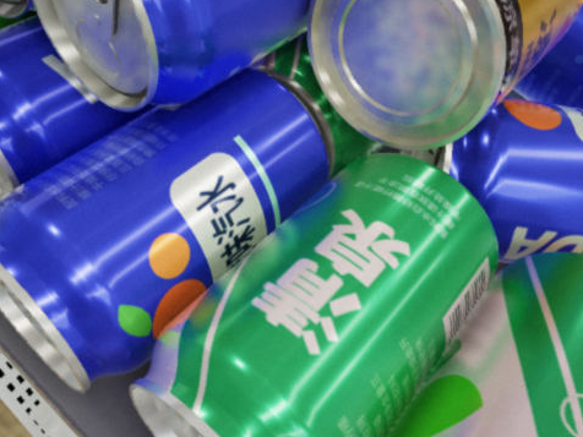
Measured from the camera, the spot at (183, 186) is 14.7 cm away.
Measured from the camera, the green can @ (259, 378) is 11.6 cm away.
Measured from the camera, the spot at (14, 173) is 16.5 cm away.
Measured from the camera, the spot at (219, 38) is 14.3 cm away.
Measured from the camera, the spot at (359, 179) is 16.6 cm away.
Measured from the camera, the spot at (101, 253) is 13.1 cm away.
Measured from the camera, the spot at (410, 109) is 16.9 cm away.
